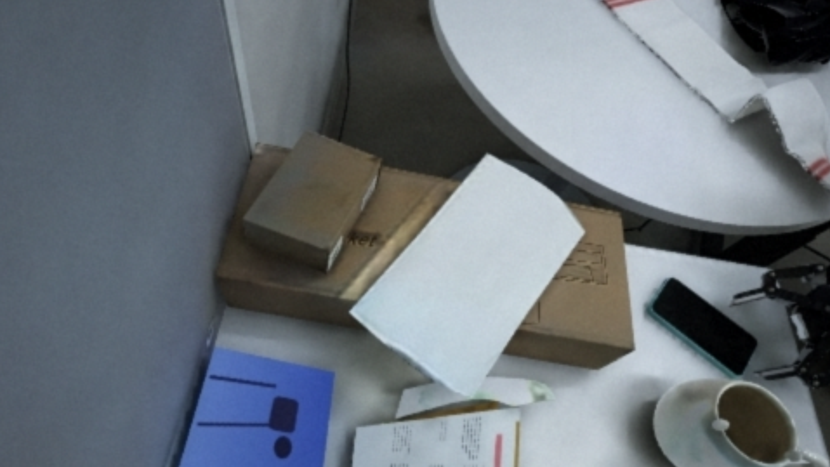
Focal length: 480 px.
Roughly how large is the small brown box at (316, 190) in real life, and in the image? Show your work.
Actual size ≈ 13.8 cm
Edge pixels: (278, 256), (344, 144)
Size in pixels = √((344 - 278)² + (256 - 144)²) = 130 px
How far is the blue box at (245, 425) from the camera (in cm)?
45.2
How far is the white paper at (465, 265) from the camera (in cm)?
51.2
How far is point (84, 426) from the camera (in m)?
0.284
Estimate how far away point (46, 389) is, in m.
0.242
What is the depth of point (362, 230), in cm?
52.9
